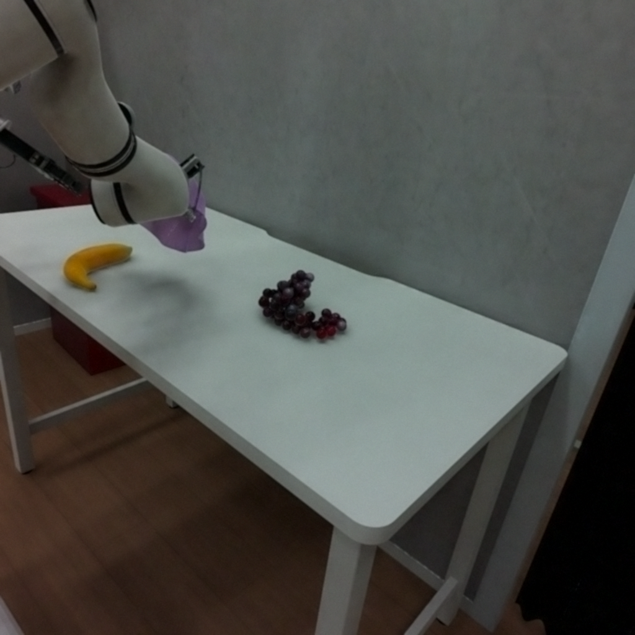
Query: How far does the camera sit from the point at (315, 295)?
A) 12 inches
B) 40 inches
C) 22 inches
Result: B) 40 inches
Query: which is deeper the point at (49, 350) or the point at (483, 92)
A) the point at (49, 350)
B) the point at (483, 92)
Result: A) the point at (49, 350)
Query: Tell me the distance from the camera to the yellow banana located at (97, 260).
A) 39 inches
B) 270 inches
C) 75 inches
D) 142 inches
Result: A) 39 inches
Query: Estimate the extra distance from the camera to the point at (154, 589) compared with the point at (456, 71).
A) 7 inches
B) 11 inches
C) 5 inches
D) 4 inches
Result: B) 11 inches
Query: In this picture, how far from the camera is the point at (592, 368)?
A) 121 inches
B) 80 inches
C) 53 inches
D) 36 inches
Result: D) 36 inches
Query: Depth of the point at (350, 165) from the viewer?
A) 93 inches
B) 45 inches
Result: B) 45 inches
